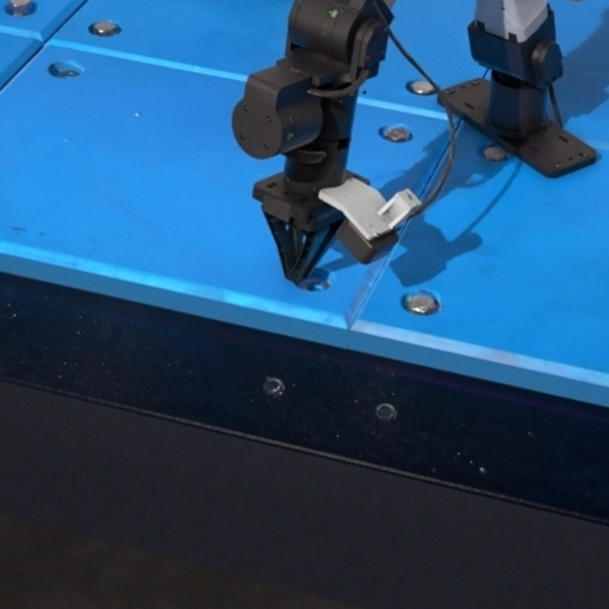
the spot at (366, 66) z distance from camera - 1.57 metres.
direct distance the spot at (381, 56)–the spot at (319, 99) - 0.07 metres.
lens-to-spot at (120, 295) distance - 1.74 metres.
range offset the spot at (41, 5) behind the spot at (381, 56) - 0.58 metres.
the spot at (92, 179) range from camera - 1.86 metres.
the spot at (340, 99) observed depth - 1.59 metres.
